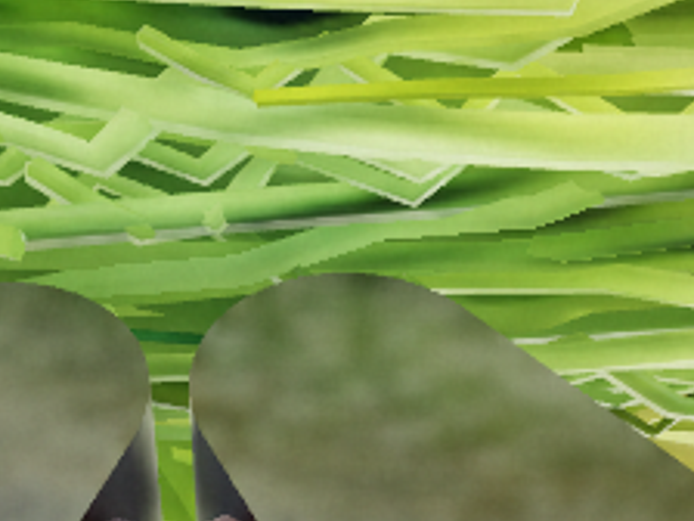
measured depth of the surface at (661, 255) - 10.1 centimeters
the surface at (670, 348) depth (from camera) - 9.9 centimeters
viewer distance to the surface at (624, 358) - 10.0 centimeters
measured depth of the surface at (252, 203) - 9.6 centimeters
3D distance between the surface at (413, 466) and the surface at (252, 203) - 2.4 centimeters
Distance (the surface at (670, 348), the surface at (497, 423)) - 2.0 centimeters
